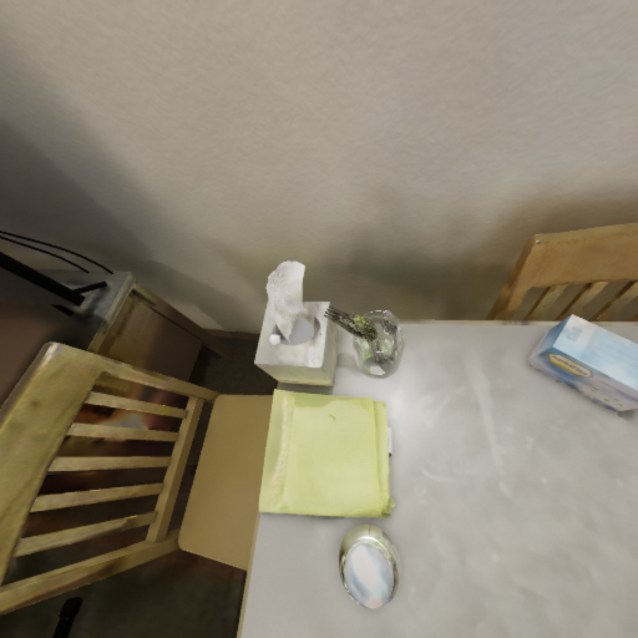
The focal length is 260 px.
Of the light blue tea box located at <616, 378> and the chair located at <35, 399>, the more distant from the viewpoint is the chair.
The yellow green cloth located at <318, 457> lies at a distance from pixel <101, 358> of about fifty centimetres.
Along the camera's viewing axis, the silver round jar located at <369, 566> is thirty-three centimetres out.
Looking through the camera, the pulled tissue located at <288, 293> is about forty centimetres away.
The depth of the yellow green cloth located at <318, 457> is forty-three centimetres.
